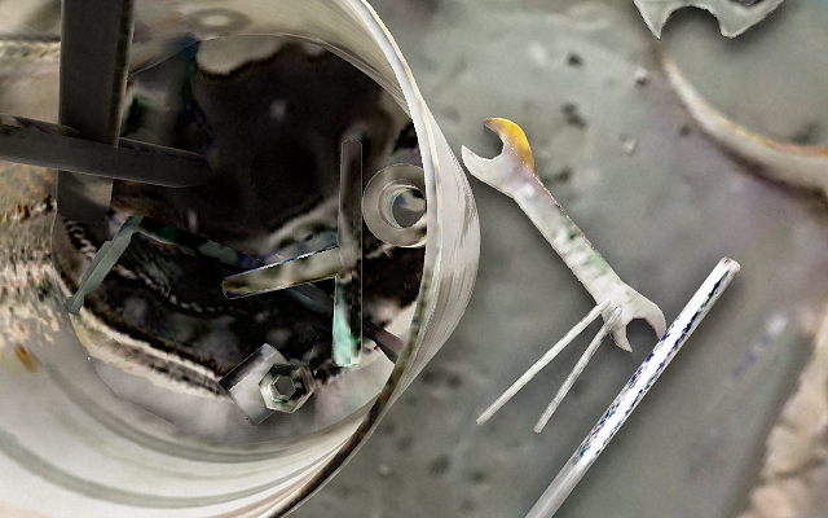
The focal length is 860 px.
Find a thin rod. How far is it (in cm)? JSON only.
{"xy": [580, 363], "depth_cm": 28.0}
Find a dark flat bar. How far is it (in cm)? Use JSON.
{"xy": [82, 108], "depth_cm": 18.9}
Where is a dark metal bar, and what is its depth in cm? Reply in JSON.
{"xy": [146, 167], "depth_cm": 21.1}
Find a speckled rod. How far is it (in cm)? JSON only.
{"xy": [639, 386], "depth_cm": 26.9}
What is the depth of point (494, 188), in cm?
29.0
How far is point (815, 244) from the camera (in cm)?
27.5
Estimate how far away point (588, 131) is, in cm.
28.6
